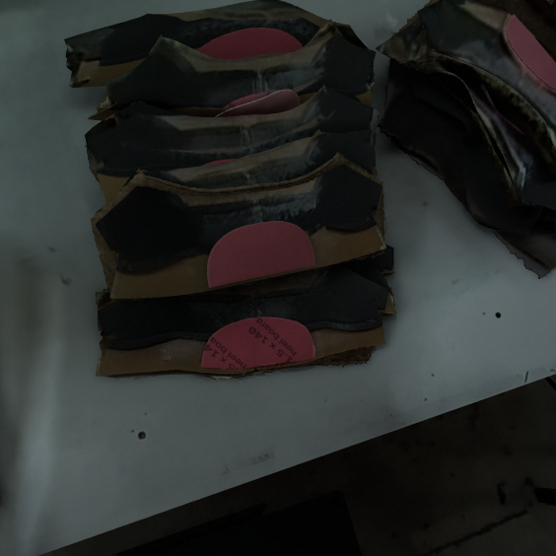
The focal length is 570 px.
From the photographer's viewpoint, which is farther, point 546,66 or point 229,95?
point 546,66

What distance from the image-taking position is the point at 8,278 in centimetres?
67.0

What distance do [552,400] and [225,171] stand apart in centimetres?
130.4

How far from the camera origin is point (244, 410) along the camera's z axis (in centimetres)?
68.4

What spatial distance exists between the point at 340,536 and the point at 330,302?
58.9 cm

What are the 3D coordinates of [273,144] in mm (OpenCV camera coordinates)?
(-5, -163, 691)

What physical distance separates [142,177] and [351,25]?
471 mm

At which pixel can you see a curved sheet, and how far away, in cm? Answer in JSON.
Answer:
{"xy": [465, 24], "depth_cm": 80.0}

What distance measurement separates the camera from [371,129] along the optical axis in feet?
2.39

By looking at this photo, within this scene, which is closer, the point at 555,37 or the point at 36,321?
the point at 36,321

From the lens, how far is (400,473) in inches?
56.04

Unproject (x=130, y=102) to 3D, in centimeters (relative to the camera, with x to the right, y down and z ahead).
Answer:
(-16.8, -20.1, 64.7)

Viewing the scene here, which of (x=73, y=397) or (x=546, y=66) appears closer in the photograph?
(x=73, y=397)

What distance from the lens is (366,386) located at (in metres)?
0.72

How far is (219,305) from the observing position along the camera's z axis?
672 mm

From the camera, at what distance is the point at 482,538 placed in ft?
4.66

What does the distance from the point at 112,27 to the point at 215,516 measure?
1.06 m

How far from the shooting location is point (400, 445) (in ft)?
4.74
